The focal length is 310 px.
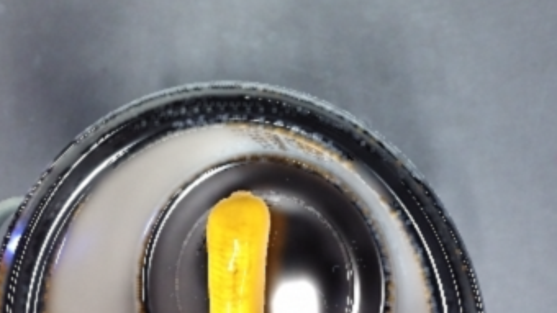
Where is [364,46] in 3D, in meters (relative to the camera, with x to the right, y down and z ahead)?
(0.079, -0.098, 0.276)

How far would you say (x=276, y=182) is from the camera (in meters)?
0.229

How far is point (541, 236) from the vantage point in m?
0.226

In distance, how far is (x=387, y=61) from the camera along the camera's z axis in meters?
0.270

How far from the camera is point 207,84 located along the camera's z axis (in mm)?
151

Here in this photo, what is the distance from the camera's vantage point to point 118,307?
0.718ft

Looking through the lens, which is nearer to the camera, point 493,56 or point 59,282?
point 59,282

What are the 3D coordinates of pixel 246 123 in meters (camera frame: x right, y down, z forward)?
(-0.015, -0.016, 0.158)

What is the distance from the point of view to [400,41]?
0.270m

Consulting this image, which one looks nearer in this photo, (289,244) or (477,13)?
(289,244)

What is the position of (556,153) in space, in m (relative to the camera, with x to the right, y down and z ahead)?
(0.225, -0.002, 0.231)

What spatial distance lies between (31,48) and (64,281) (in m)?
0.286

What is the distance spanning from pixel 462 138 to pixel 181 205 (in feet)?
0.778

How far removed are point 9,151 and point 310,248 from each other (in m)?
0.333

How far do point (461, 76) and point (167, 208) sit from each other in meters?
0.266

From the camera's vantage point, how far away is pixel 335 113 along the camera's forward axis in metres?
0.137

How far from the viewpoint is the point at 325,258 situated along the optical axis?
21.1 cm

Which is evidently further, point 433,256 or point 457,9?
point 457,9

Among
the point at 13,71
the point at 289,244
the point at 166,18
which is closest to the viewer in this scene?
the point at 289,244

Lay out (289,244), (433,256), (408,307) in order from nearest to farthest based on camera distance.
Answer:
1. (433,256)
2. (408,307)
3. (289,244)

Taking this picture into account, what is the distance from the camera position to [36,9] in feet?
1.170

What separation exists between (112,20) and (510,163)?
0.399 meters

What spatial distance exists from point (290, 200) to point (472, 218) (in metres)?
0.152
